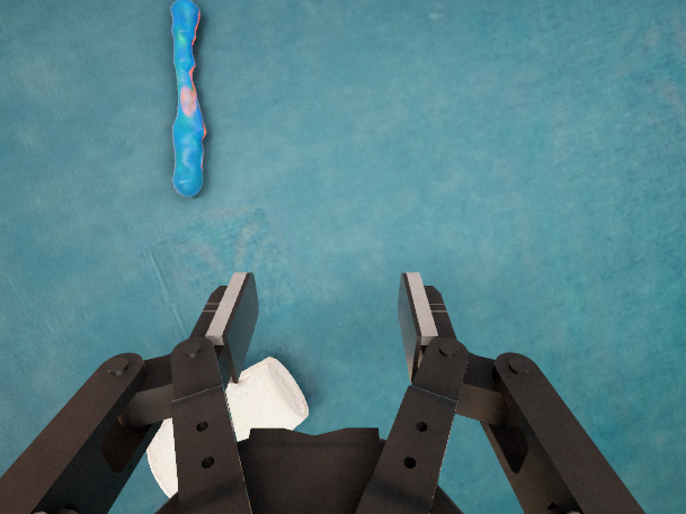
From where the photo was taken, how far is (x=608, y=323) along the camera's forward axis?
30.7 centimetres

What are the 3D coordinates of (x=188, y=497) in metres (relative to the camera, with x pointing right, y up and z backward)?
(-0.029, -0.046, -0.074)

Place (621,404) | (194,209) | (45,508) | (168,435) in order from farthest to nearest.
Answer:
(621,404) > (194,209) > (168,435) > (45,508)

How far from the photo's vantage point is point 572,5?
26.7 cm

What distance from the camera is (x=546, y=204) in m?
0.29

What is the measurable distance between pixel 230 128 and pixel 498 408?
0.25m

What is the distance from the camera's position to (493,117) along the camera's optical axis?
0.28 metres

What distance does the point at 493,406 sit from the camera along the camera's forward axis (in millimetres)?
109

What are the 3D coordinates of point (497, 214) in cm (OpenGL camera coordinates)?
(11.7, 3.2, -29.1)

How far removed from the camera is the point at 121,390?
10.1cm

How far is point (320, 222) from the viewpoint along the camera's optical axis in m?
0.29

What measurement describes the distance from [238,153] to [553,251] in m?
0.25

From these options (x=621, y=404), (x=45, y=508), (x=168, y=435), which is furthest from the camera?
(x=621, y=404)

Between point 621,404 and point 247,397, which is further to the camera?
point 621,404

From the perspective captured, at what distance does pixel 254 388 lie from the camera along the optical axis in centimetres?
26.3

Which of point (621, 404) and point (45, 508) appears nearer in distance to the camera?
point (45, 508)

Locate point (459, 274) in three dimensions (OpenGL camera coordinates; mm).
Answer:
(90, -14, -299)

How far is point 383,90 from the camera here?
27.5cm

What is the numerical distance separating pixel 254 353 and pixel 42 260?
0.17m

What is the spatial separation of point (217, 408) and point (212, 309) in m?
0.05

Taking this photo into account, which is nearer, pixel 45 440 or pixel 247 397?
pixel 45 440

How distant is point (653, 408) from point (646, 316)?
0.08 metres

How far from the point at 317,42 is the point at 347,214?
0.397 ft
